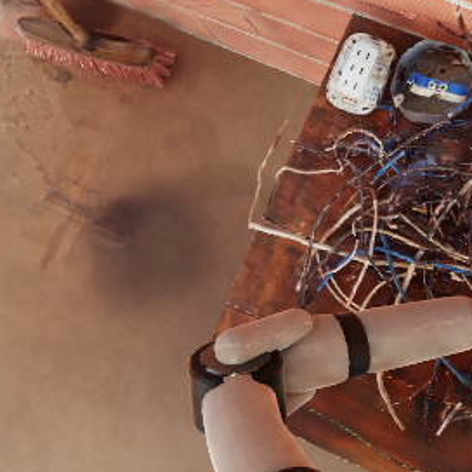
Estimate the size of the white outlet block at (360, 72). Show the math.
Actual size ≈ 9.7 cm
Endpoints: (347, 110), (374, 36)
Apparent size = √((374 − 347)² + (110 − 36)²) = 79 px
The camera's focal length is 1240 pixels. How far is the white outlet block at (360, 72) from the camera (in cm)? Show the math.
Distance = focal length × actual size ÷ apparent size = 1240 × 9.7 ÷ 79 = 152.3 cm
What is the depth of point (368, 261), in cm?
147.2
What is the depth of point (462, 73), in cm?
148.9
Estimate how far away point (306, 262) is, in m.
1.482
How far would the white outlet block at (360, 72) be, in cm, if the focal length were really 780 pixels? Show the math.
Distance = focal length × actual size ÷ apparent size = 780 × 9.7 ÷ 79 = 95.8 cm
